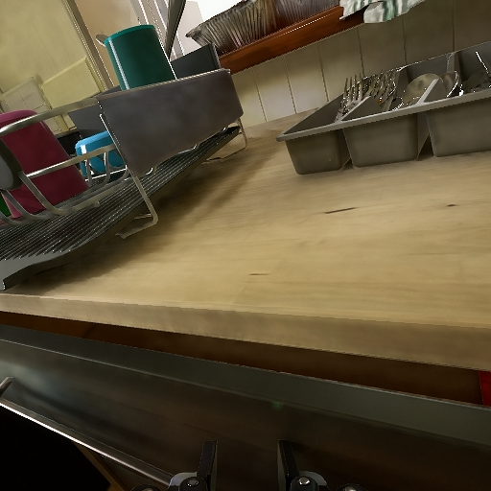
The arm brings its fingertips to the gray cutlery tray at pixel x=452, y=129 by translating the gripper fifteen centimetres right, twenty-one centimetres up and three centimetres forward.
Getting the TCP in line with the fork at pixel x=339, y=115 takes eleven centimetres right and twenty-eight centimetres up.
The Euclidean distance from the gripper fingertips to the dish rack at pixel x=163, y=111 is thirty centimetres.
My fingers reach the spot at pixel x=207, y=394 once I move two centimetres left, three centimetres up and one centimetre forward.
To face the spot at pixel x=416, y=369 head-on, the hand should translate eighteen centimetres right and zero centimetres up.
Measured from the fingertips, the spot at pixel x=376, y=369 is twenty-three centimetres away.
